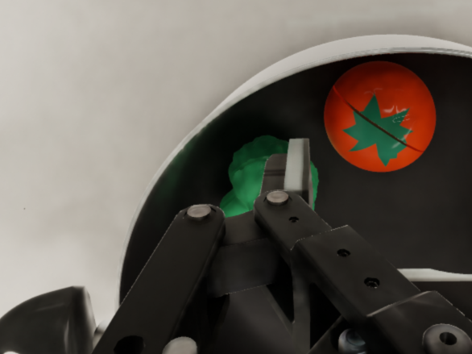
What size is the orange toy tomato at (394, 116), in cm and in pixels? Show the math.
True size ≈ 5.7 cm
Endpoints: (323, 116), (435, 116)
Size in the image = 435 - 323 = 112 px
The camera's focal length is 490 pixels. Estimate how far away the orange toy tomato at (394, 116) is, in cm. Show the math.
Depth = focal length · true size / size in the image = 490 · 5.7 / 112 = 24.9 cm
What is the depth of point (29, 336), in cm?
21.5
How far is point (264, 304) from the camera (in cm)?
32.1
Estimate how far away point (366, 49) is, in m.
0.178
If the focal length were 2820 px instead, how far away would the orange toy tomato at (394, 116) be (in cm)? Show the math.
Depth = focal length · true size / size in the image = 2820 · 5.7 / 112 = 143.5 cm
